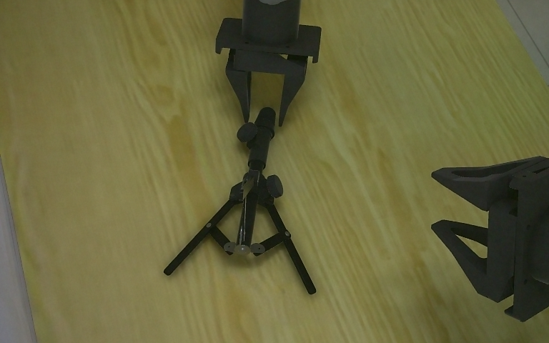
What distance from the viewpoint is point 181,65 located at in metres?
0.954

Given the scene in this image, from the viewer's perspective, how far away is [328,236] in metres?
0.852

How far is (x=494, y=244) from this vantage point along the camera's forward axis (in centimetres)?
56.2

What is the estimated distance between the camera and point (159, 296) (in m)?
0.808

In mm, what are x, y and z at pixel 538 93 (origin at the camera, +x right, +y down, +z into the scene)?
(302, -89, 964)

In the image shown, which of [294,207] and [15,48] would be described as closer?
[294,207]

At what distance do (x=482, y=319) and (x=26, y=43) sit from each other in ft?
1.899

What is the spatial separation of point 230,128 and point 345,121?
12.7cm

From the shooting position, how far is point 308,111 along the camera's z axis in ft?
3.056

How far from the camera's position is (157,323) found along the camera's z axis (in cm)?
79.3

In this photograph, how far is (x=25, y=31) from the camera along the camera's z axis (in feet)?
3.167

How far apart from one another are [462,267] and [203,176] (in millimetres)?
354

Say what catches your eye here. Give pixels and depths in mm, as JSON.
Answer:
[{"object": "black tabletop tripod", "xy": [251, 133], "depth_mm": 862}]

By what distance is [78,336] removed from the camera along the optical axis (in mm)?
782

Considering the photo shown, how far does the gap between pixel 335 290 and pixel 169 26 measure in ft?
1.230

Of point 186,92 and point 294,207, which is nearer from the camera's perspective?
point 294,207

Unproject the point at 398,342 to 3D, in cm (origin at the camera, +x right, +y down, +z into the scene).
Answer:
(11.7, 16.2, 79.8)

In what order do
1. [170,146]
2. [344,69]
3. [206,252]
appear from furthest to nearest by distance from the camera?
[344,69]
[170,146]
[206,252]
